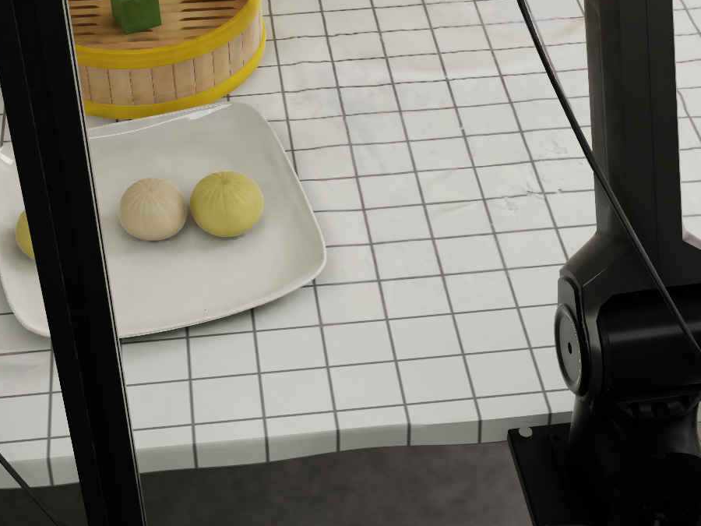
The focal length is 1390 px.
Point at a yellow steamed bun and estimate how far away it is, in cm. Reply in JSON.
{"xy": [217, 195], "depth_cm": 103.4}
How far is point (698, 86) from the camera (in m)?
1.19
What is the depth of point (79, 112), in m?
0.58
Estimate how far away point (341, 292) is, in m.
1.01
